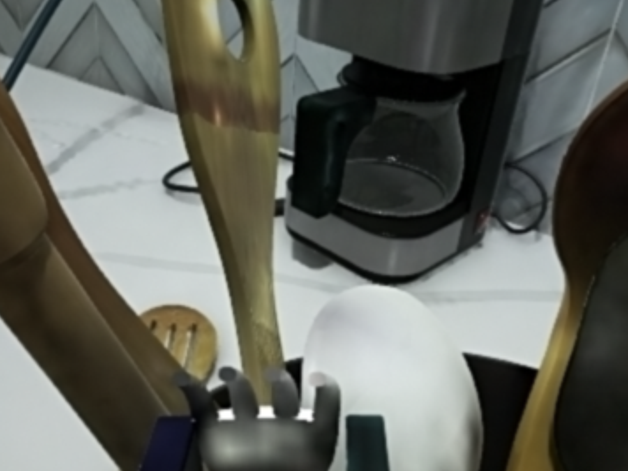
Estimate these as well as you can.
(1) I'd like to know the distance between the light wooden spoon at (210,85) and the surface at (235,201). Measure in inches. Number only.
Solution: 1.3
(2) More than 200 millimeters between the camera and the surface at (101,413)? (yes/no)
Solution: no
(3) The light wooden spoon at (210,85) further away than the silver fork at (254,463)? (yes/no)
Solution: yes
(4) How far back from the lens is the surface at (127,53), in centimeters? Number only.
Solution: 82.7
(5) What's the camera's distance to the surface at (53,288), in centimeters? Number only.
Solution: 12.4
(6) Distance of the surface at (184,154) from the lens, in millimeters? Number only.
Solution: 716
